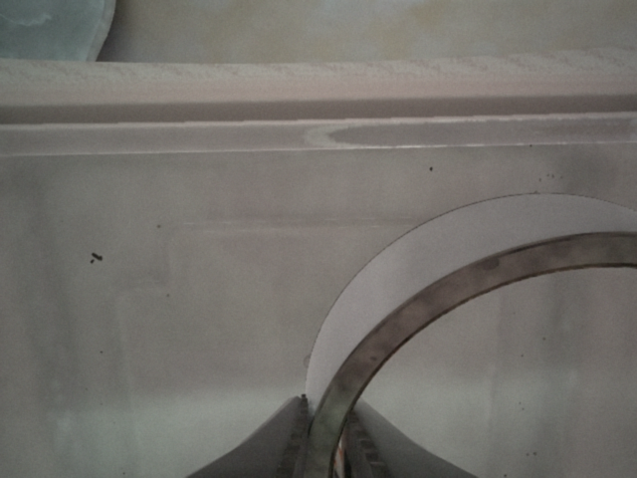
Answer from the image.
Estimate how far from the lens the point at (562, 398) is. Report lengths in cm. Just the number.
18.2
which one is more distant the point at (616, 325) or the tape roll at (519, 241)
point at (616, 325)
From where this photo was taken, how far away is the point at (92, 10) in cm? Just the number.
13.8
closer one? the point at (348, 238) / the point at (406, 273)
point at (406, 273)
